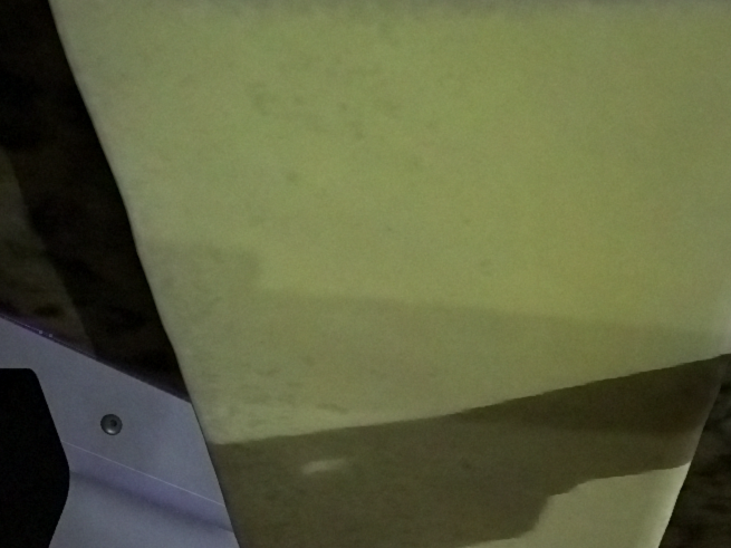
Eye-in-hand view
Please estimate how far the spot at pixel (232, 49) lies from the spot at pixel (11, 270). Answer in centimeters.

7.3 centimeters

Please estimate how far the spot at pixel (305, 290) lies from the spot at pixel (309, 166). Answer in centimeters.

1.9 centimeters

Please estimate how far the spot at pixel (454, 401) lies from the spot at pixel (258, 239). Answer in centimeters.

3.7 centimeters

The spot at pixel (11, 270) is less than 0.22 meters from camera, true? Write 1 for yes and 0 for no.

1

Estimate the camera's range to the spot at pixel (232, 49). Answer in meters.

0.080 meters

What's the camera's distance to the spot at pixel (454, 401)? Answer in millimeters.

118 millimeters

